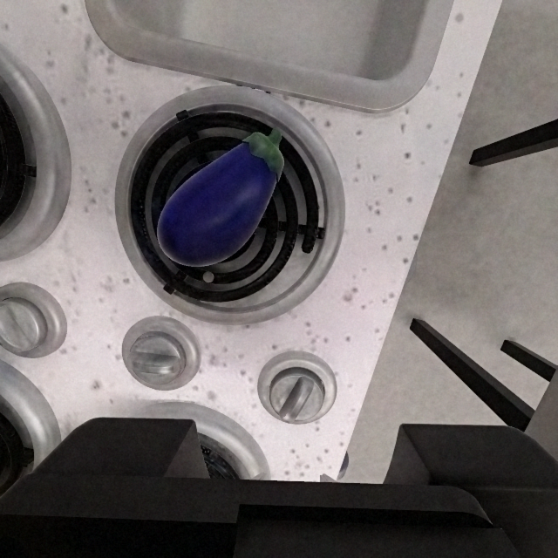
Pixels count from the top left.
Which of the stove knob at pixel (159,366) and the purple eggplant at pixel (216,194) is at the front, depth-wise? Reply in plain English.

The purple eggplant, I think.

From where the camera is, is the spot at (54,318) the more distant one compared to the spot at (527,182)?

No

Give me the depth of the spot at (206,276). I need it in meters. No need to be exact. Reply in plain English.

It's 0.16 metres away.

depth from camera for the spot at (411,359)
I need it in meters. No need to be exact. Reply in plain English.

0.83 metres.

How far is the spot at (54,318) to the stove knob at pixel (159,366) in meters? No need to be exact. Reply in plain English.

Approximately 0.08 metres.

